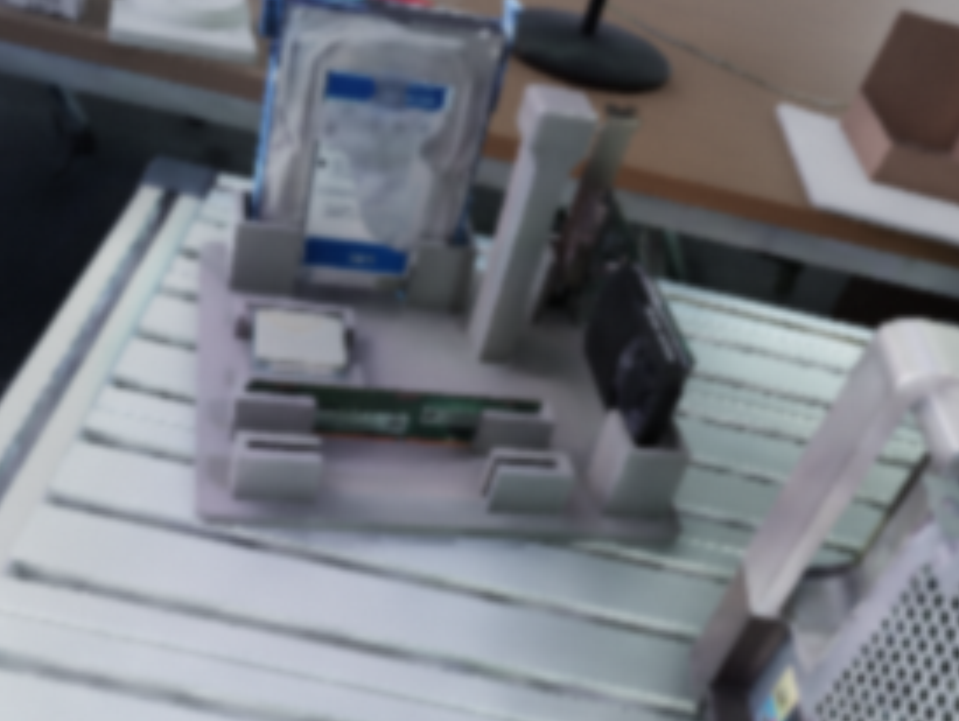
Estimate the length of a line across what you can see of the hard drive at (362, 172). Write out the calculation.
Actual size ≈ 14.7 cm
Edges: (344, 286), (391, 0)
Apparent size = √((391 - 344)² + (286 - 0)²) = 290 px
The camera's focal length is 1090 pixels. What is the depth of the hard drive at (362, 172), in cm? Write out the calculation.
Distance from the camera = focal length · actual size / apparent size = 1090 · 14.7 / 290 = 55.3 cm
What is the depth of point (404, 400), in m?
0.487
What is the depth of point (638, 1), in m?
1.422
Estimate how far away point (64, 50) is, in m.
0.977
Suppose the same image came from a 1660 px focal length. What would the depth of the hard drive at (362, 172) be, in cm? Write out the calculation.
Distance from the camera = focal length · actual size / apparent size = 1660 · 14.7 / 290 = 84.1 cm
